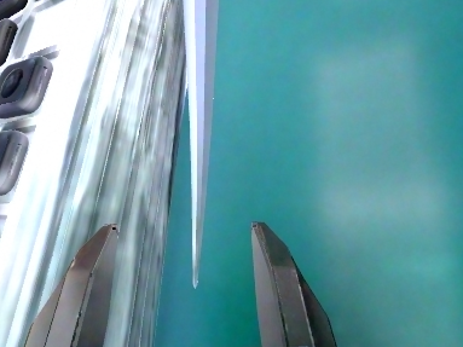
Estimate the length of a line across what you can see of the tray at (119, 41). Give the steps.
Actual size ≈ 1.8 cm
Edge pixels: (88, 119), (114, 126)
Size in the image = √((114 − 88)² + (126 − 119)²) = 27 px
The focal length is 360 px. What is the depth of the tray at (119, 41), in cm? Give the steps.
Depth = focal length × actual size ÷ size in the image = 360 × 1.8 ÷ 27 = 24.0 cm
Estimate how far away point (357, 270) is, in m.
0.203
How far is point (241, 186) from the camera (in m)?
0.260
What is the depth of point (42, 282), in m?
0.203
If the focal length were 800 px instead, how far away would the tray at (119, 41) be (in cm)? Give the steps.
Depth = focal length × actual size ÷ size in the image = 800 × 1.8 ÷ 27 = 53.3 cm
